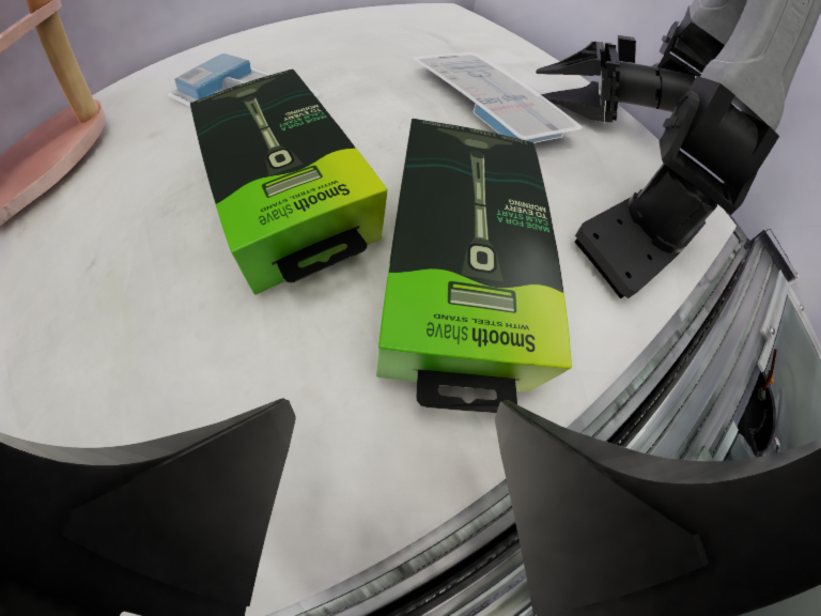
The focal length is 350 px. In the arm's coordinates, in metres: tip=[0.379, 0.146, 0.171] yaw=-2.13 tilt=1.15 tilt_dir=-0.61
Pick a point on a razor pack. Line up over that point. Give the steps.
Razor pack: pixel (492, 95)
Where the gripper would land: (383, 434)
Offset right in the image ≈ 0.101 m
Offset up in the image ≈ 0.325 m
Image right, in the arm's axes = (cos(yaw), sin(yaw)) = (cos(-2.13), sin(-2.13)) = (-0.531, -0.848)
Image up, in the arm's axes = (-sin(yaw), cos(yaw)) = (0.848, -0.531)
Move = offset right · image right + offset up · image up = 0.101 · (-0.531, -0.848) + 0.325 · (0.848, -0.531) = (0.222, -0.258) m
Target = tip + move = (0.379, 0.146) + (0.222, -0.258) = (0.601, -0.112) m
Distance to move = √(0.222² + (-0.258)²) = 0.340 m
Lined up before the move (within 0.02 m)? 0.340 ≥ 0.02, so no
